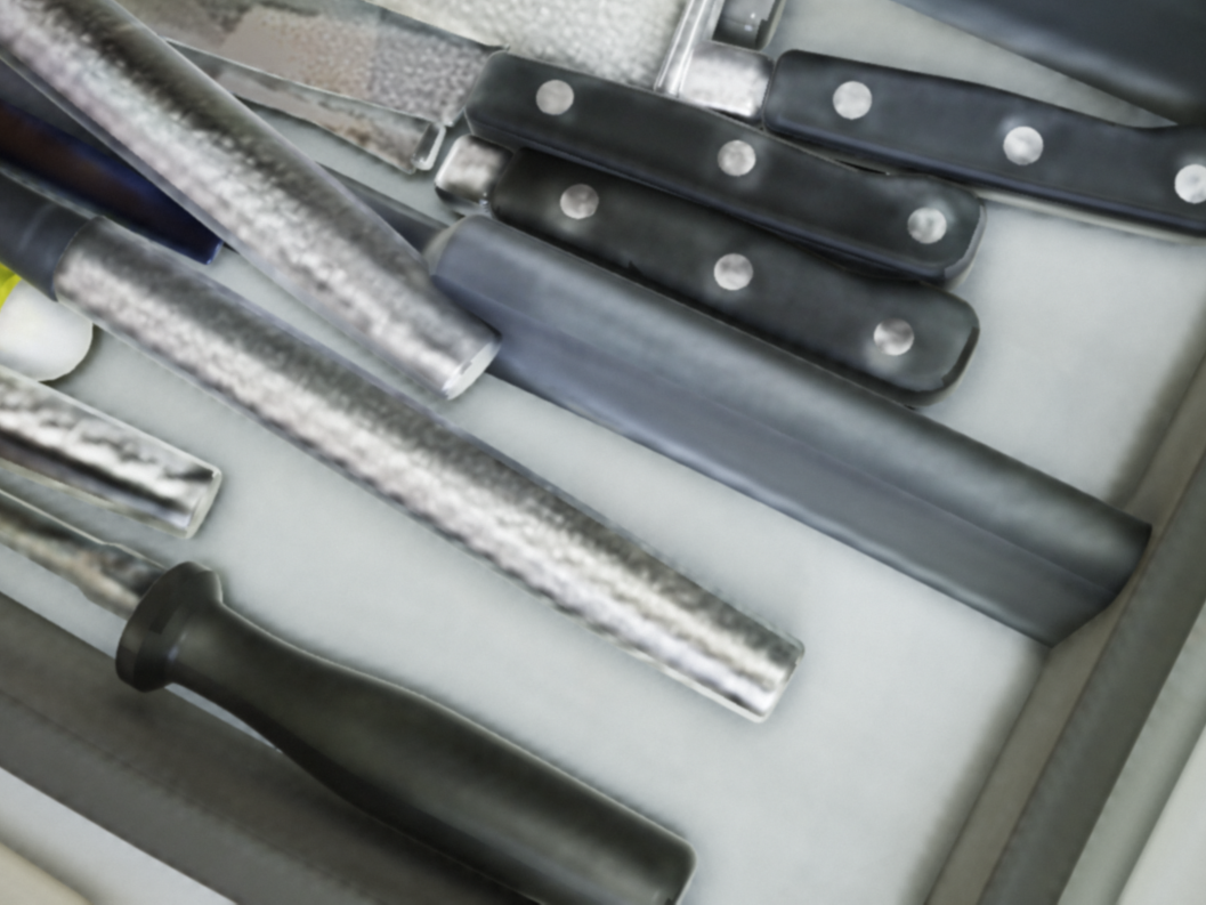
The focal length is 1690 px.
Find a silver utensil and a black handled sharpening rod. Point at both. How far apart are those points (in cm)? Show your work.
Silver utensil: at (69, 252), depth ≈ 31.8 cm
Black handled sharpening rod: at (180, 638), depth ≈ 30.4 cm
Offset in the image plane ≈ 7.5 cm
Depth offset = 31.8 − 30.4 = 1.4 cm
Straight-line distance = √(offset in the image plane² + depth offset²) = √(7.5² + 1.4²) = 7.6 cm
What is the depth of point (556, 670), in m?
0.322
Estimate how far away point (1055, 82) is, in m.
0.346
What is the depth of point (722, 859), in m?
0.308
